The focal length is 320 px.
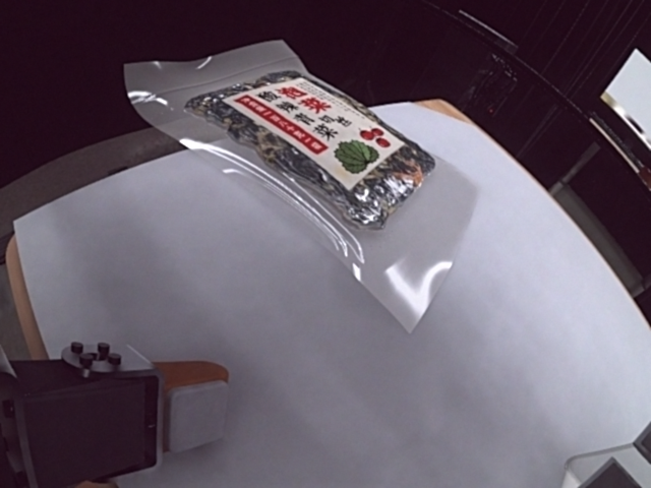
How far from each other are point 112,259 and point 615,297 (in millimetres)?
508

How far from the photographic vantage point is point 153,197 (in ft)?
0.535

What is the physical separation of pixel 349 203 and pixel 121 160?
112.1cm

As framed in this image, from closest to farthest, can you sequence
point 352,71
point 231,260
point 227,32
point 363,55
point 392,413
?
point 392,413, point 231,260, point 227,32, point 363,55, point 352,71

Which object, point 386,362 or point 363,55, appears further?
point 363,55

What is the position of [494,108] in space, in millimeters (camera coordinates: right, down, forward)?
(876, -702, 1387)

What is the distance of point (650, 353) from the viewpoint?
0.836 feet

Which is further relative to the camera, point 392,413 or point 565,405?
point 565,405

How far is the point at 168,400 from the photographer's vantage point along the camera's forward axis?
0.075 m

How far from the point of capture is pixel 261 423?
0.381 ft

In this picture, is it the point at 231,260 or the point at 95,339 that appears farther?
the point at 231,260

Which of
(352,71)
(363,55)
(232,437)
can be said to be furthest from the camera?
(352,71)

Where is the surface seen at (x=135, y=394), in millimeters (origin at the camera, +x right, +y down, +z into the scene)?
(-50, 40, 67)

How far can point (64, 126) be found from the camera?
0.830 m

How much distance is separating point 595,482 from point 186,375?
0.165m

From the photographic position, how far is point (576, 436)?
152 millimetres

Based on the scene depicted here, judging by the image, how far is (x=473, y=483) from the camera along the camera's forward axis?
0.396ft

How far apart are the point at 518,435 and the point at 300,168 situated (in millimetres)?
214

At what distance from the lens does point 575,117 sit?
733 millimetres

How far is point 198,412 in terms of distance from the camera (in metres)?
0.083

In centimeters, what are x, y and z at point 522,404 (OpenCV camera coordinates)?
(12.5, 10.2, 15.8)

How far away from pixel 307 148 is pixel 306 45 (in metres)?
1.425

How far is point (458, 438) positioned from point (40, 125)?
1336 mm
